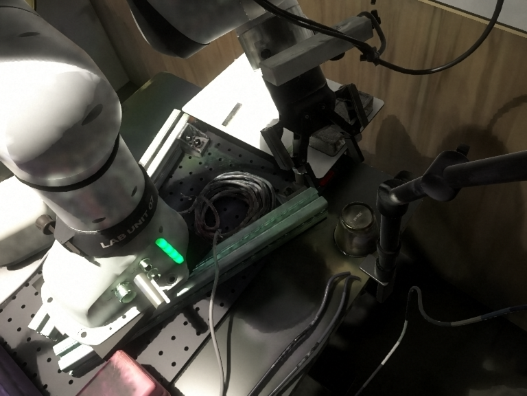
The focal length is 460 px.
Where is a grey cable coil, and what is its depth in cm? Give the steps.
Location: (202, 228)
Edges: (194, 221), (271, 185)
Size in pixels = √((271 − 194)² + (221 − 185)²) = 85 px
Actual size ≈ 13.6 cm
Depth = focal length × actual size / size in pixels = 460 × 13.6 / 85 = 73.6 cm
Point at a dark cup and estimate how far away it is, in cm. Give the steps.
Location: (364, 239)
Edges: (351, 256), (363, 202)
Size in pixels = √((363 − 351)² + (256 − 202)²) = 55 px
Actual size ≈ 8.4 cm
Depth = focal length × actual size / size in pixels = 460 × 8.4 / 55 = 70.3 cm
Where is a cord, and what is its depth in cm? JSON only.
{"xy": [279, 357], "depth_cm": 60.8}
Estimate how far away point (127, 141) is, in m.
0.890
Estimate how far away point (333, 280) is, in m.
0.657
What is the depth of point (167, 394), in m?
0.587
